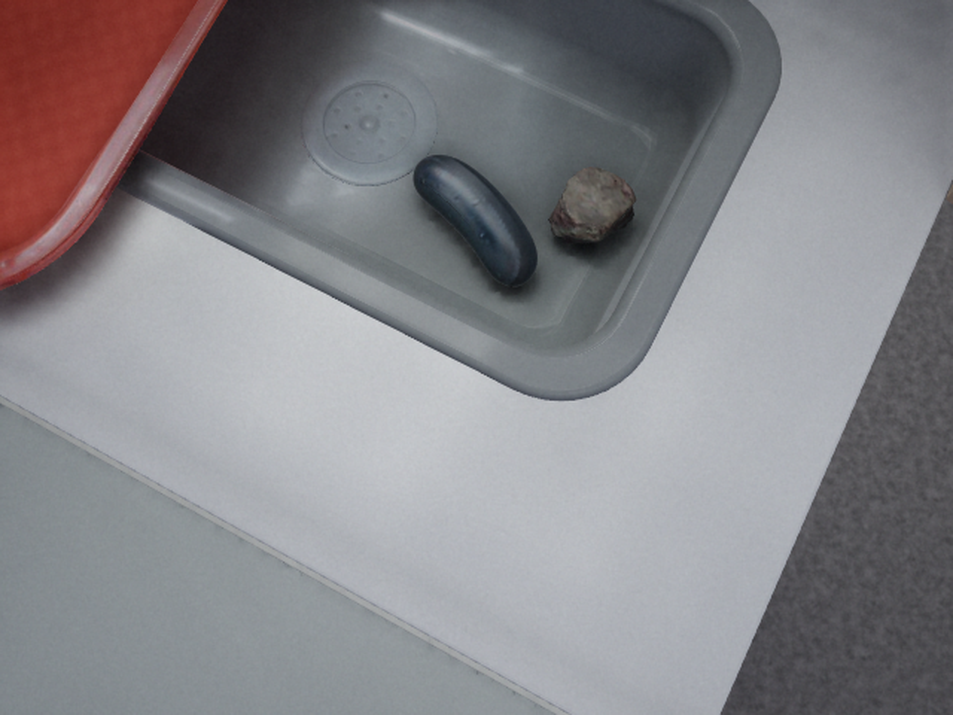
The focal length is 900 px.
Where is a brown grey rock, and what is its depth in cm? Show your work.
Location: (602, 212)
Endpoints: (578, 242), (613, 173)
Size in the image = √((613 - 578)² + (242 - 173)²) = 77 px
True size ≈ 3.2 cm
Depth = focal length × true size / size in the image = 900 × 3.2 / 77 = 37.4 cm
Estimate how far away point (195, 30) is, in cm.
32.9
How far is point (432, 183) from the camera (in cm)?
37.7
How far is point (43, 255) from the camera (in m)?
0.308
